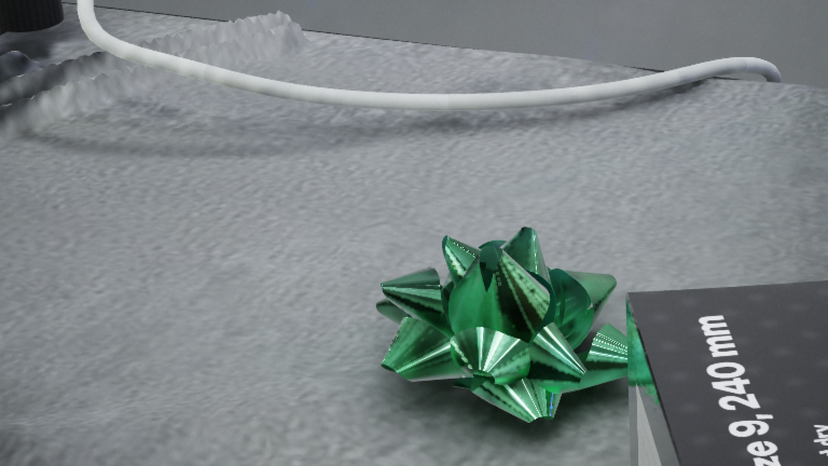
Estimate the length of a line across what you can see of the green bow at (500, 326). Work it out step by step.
Real size ≈ 5.2 cm
Edges: (393, 339), (599, 316)
Size in pixels = √((599 − 393)² + (339 − 316)²) = 207 px
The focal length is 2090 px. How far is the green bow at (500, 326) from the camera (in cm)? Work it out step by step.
Distance = focal length × real size / size in pixels = 2090 × 5.2 / 207 = 52.5 cm
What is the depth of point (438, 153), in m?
0.65
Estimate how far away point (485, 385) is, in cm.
49.3
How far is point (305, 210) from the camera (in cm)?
61.6
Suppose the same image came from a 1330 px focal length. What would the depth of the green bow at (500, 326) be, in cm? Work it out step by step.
Distance = focal length × real size / size in pixels = 1330 × 5.2 / 207 = 33.4 cm
